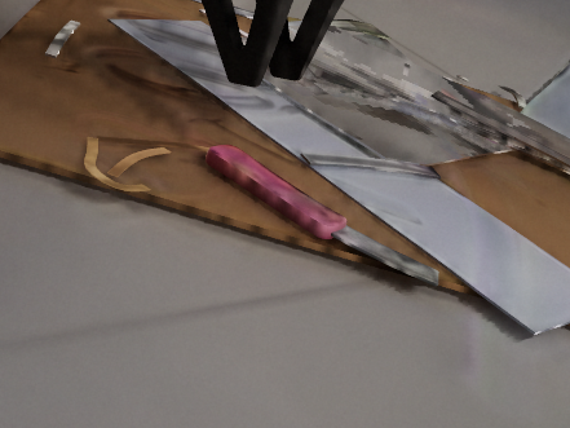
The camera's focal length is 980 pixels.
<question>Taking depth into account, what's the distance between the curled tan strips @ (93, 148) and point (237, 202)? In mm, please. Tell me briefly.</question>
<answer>Around 63 millimeters, point to point.</answer>
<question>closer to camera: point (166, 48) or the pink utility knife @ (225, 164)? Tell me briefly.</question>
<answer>the pink utility knife @ (225, 164)</answer>
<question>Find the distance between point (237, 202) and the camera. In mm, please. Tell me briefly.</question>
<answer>That's 401 millimeters.</answer>
